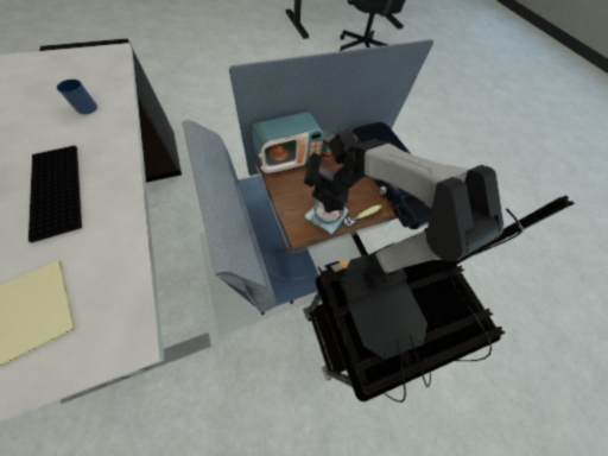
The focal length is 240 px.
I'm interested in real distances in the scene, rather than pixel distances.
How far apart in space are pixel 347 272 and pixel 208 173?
0.516 meters

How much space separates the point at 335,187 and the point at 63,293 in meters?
0.775

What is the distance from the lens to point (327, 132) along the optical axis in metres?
0.878

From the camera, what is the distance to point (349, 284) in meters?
0.695

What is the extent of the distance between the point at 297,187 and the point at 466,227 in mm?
586

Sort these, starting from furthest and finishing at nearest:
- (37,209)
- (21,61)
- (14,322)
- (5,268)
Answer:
(21,61), (37,209), (5,268), (14,322)

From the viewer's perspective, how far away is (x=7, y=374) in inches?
21.63

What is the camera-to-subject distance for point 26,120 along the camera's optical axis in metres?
0.910

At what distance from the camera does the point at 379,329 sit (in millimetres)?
659

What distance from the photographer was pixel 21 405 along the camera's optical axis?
526mm

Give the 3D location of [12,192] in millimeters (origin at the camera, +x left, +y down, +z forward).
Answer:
(937, -113, 764)

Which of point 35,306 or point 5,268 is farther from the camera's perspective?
point 5,268

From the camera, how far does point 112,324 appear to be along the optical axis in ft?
2.012

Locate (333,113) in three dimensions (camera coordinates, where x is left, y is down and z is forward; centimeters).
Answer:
(-10.8, -42.4, 87.9)

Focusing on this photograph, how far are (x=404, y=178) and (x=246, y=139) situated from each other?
605 mm

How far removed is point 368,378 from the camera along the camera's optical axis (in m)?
0.656

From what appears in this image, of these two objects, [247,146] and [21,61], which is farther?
[21,61]
